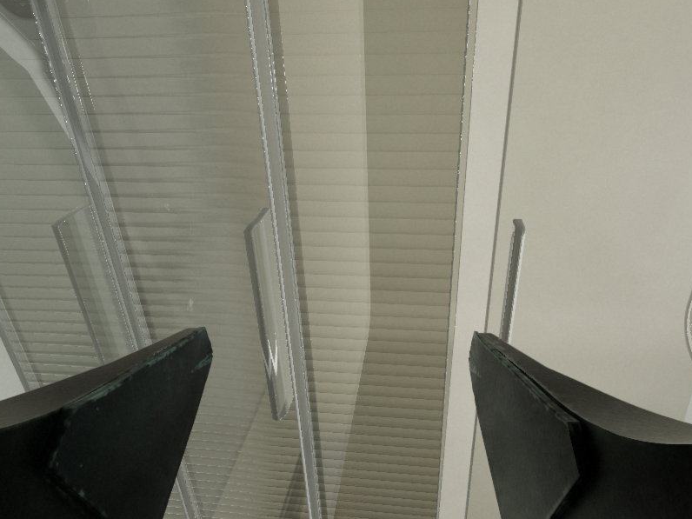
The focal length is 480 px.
Query: Is pixel (160, 463) further back in the scene than pixel (96, 397)?
Result: yes
Query: depth of pixel (98, 493)
Give it in inches. No need to be exact.
Result: 4 inches
Query: Assess if pixel (527, 515) is at a larger distance from the camera than pixel (580, 462).
Result: yes
Query: Which one's nearer, pixel (642, 438) or pixel (116, 472)?
Result: pixel (642, 438)
Query: Please compute the straight-line distance between pixel (527, 515) and pixel (116, 472). Give it in inches. No need to be exact.
Result: 3 inches
Query: How long would a straight line from pixel (642, 438) to pixel (160, 463) be in inches? No need to be exact.
Result: 4 inches
Query: How far is pixel (96, 397) to pixel (580, 462) in inches? No need to be exact.
Result: 3 inches
